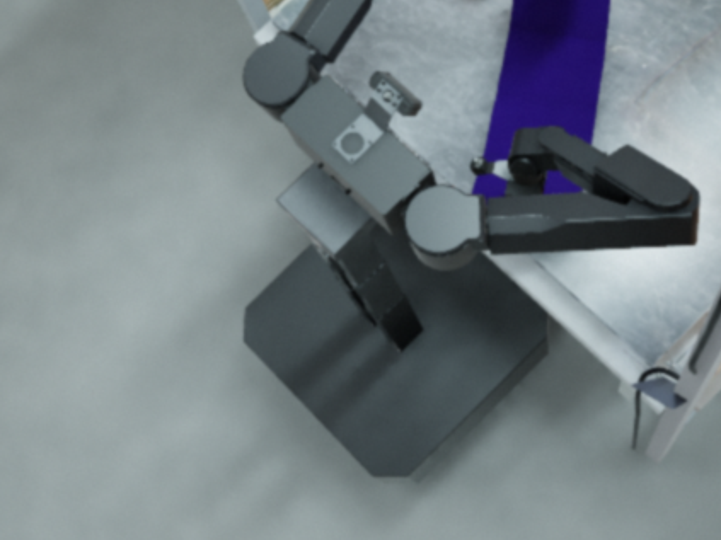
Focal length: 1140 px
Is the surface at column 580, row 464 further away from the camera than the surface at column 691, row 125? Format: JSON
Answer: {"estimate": true}
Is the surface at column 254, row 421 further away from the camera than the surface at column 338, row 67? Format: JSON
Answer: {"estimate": true}
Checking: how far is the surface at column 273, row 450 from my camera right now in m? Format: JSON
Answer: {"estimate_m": 3.07}
